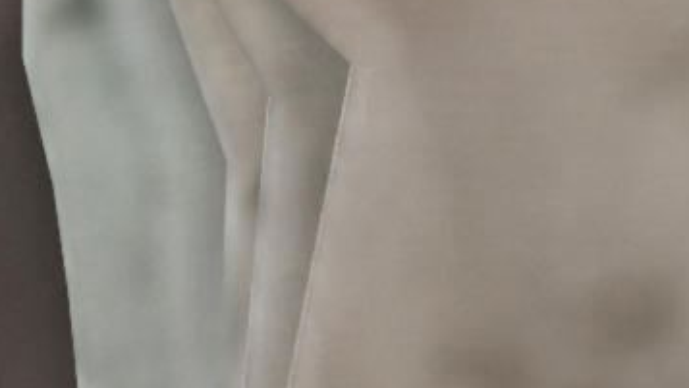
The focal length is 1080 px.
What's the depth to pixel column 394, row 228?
The camera depth at pixel column 394, row 228 is 126 mm.
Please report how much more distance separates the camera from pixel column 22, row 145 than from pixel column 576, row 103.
Behind pixel column 576, row 103, at a greater camera distance, sits pixel column 22, row 145, by 33 mm.
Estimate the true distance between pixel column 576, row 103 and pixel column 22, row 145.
Measured point to point, pixel column 576, row 103 and pixel column 22, row 145 are 78 mm apart.
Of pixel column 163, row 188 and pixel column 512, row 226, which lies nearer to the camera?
Comparing pixel column 163, row 188 and pixel column 512, row 226, the smaller distance from the camera belongs to pixel column 512, row 226.
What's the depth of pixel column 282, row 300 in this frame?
Pixel column 282, row 300 lies at roughly 138 mm from the camera.
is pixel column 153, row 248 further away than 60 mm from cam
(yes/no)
yes
